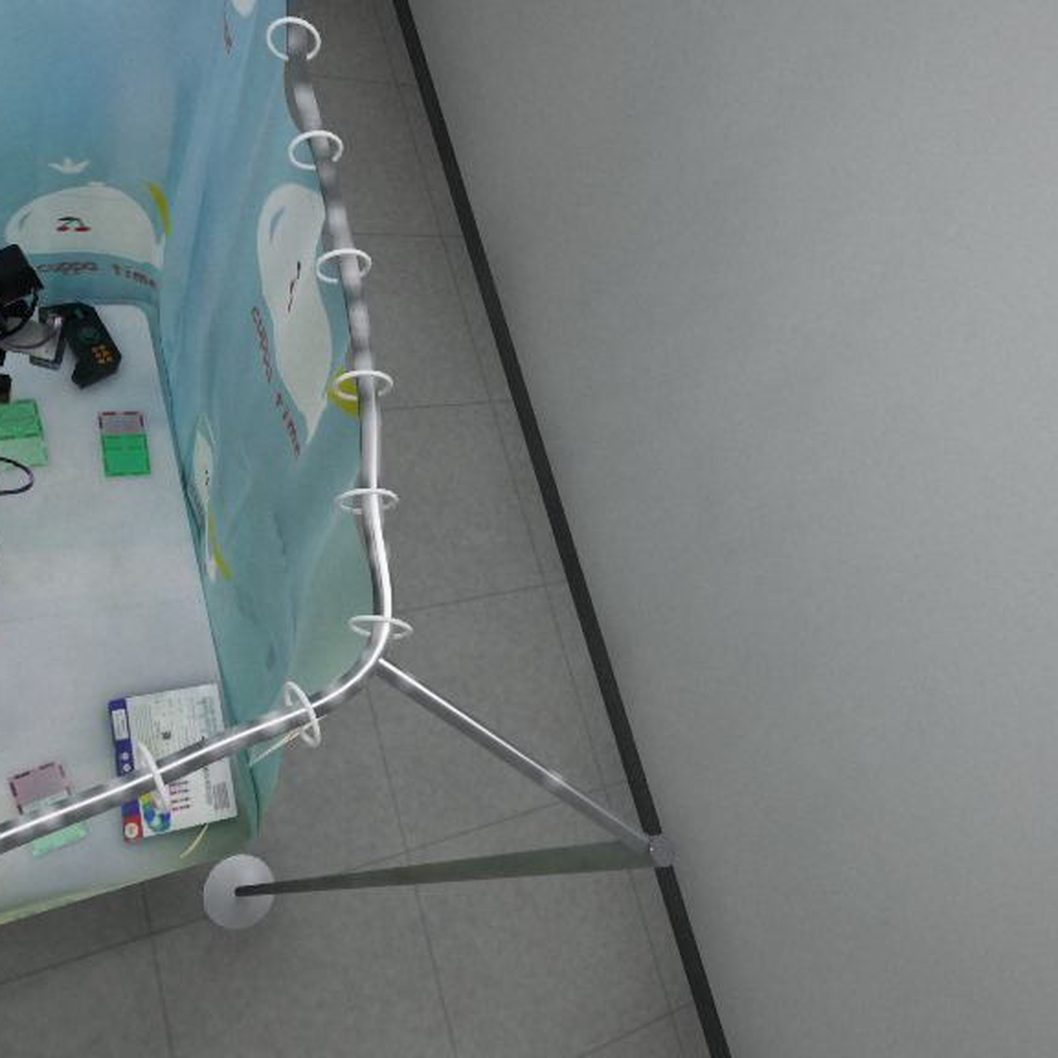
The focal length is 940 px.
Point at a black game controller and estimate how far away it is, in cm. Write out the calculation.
Position in the image: (101, 353)
Endpoints: (61, 305), (102, 378)
Apparent size = sqrt((102 - 61)**2 + (378 - 305)**2) = 84 px
Actual size ~ 15.0 cm
Depth = focal length * actual size / apparent size = 940 * 15.0 / 84 = 167.9 cm
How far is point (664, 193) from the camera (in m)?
2.240
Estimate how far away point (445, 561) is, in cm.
267.3
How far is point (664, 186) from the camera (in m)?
2.237
